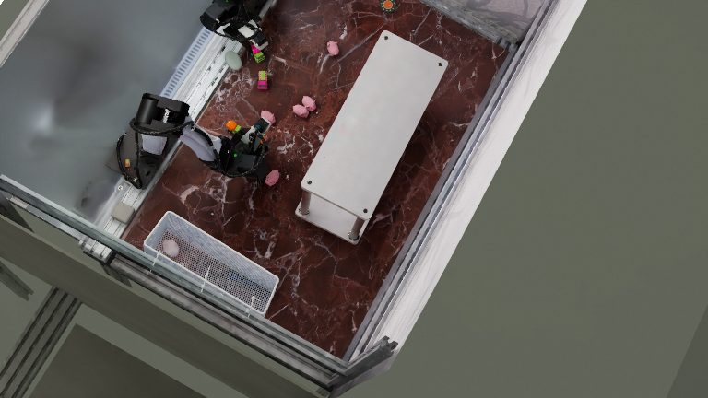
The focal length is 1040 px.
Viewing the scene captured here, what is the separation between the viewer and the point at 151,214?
2.954 meters

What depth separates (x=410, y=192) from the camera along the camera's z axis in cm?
305.6

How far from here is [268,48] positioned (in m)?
3.120

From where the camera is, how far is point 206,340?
6.906 feet

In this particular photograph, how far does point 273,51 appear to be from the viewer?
10.234 feet

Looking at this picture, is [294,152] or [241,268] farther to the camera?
[294,152]

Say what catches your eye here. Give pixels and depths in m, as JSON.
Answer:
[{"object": "white mesh basket", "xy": [156, 239], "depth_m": 2.661}]

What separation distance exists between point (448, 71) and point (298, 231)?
2.241 ft

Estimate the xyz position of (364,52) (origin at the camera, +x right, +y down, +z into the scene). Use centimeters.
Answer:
(3.2, -44.3, 315.2)

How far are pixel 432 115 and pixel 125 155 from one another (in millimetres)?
911

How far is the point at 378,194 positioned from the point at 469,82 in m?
0.666

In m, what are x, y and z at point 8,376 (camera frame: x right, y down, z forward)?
(-0.929, 0.477, 2.797)

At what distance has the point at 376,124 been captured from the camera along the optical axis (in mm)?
2727

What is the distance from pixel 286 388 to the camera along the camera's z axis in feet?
7.046

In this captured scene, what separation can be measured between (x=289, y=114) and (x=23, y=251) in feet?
3.109

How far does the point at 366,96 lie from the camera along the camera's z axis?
2746 mm

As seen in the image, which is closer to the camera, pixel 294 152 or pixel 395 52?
pixel 395 52
